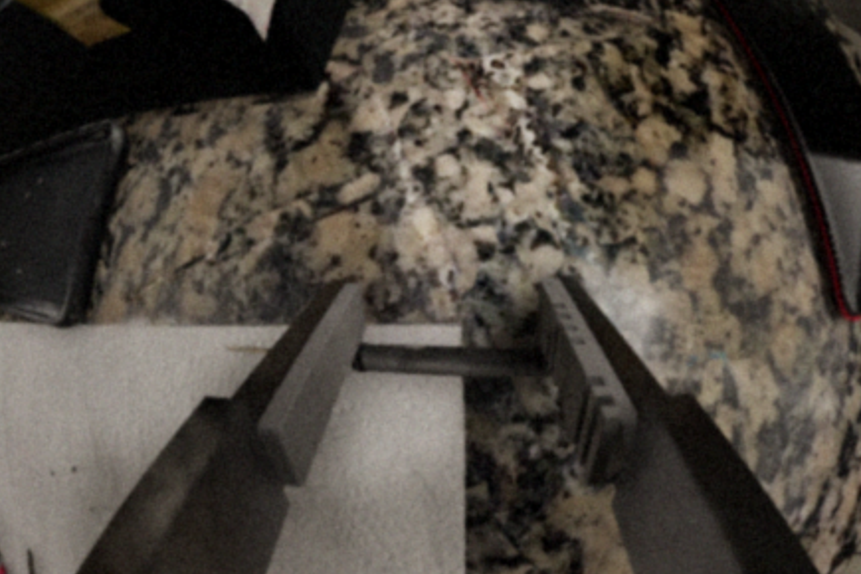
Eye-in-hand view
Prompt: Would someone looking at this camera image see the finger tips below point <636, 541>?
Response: No

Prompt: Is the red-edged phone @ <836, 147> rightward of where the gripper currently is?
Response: Yes

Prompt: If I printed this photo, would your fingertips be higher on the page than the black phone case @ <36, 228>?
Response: No

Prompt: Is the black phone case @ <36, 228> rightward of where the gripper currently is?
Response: No

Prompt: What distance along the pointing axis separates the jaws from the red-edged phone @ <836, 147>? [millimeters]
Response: About 27 mm

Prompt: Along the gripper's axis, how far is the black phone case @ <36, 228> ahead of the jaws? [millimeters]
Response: About 20 mm

